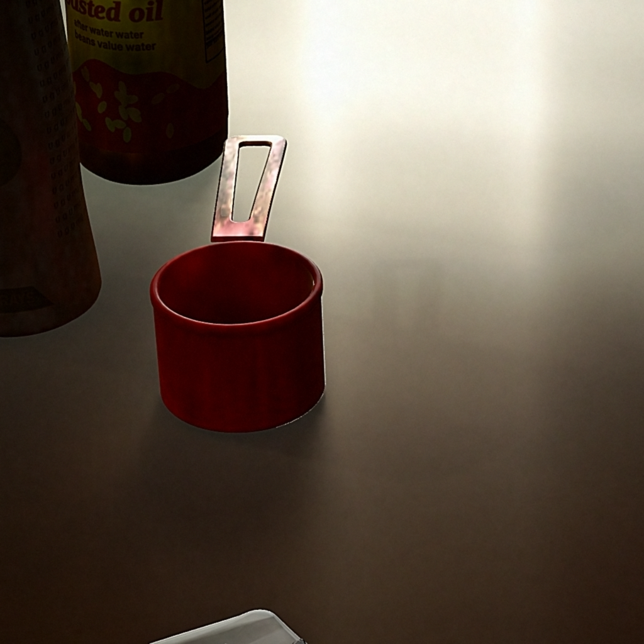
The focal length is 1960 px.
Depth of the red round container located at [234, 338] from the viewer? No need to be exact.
Somewhere near 55 cm.
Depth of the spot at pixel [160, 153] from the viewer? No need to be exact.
Somewhere near 69 cm.
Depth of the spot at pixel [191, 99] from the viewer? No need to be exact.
Somewhere near 68 cm.
